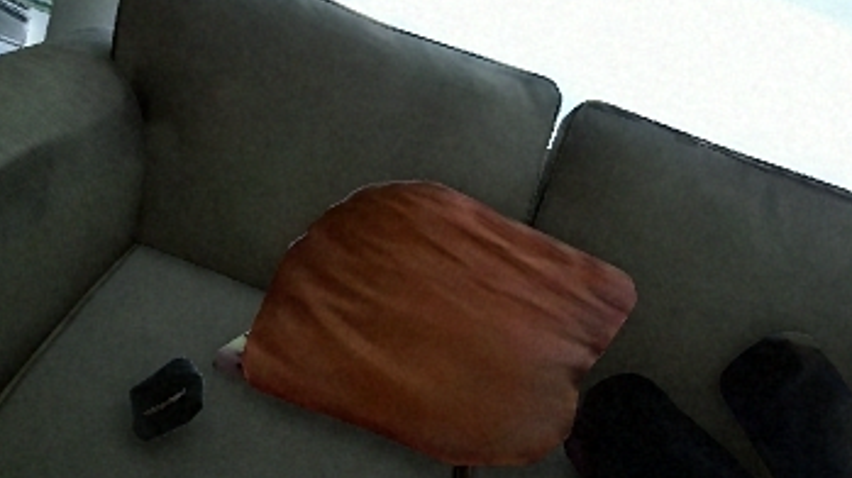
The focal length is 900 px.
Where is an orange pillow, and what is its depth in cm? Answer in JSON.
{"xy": [467, 281], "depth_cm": 116.4}
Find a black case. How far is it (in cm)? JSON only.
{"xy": [159, 410], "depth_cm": 95.7}
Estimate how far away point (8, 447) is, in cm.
91.2
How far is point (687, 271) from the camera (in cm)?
132.4
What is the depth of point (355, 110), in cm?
134.4
